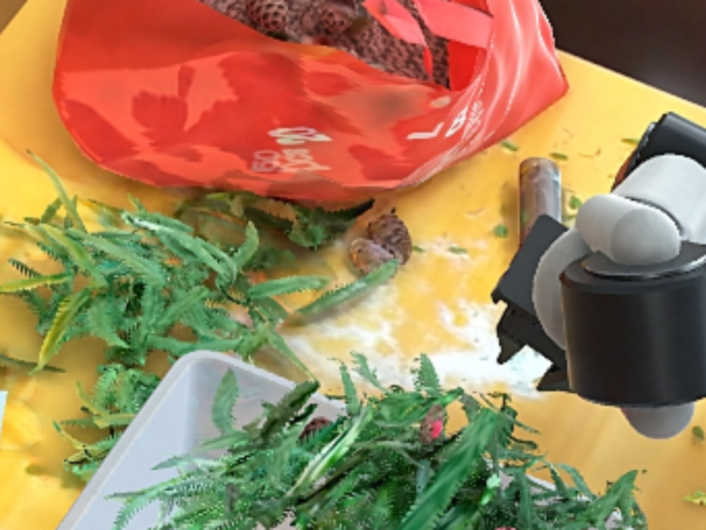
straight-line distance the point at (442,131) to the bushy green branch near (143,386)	0.25m
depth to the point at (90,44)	3.14m
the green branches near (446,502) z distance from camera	2.71m
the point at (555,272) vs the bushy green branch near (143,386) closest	the point at (555,272)
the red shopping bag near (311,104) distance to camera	3.09m
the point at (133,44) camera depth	3.12m
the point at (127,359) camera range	3.08m
